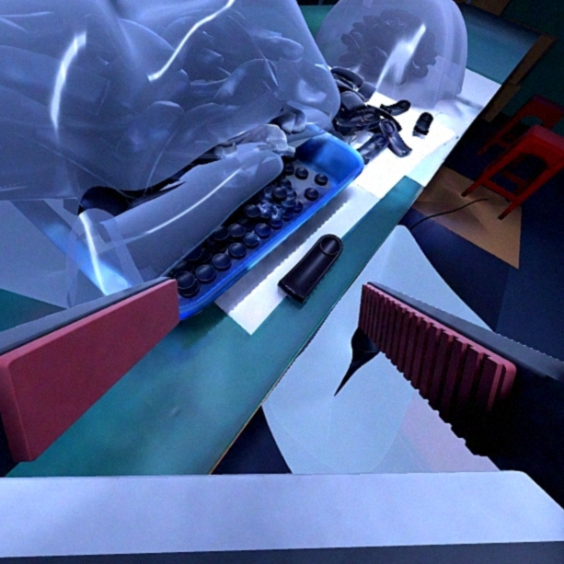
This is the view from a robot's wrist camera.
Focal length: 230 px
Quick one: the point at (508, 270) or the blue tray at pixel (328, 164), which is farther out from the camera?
The point at (508, 270)

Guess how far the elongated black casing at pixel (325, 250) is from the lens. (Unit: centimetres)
Approx. 21.9 centimetres

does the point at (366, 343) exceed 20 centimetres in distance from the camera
Yes

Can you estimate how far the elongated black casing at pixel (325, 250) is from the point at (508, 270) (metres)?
Approx. 1.826 metres

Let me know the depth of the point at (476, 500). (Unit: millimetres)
Approx. 19 millimetres

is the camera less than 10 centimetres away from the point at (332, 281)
No

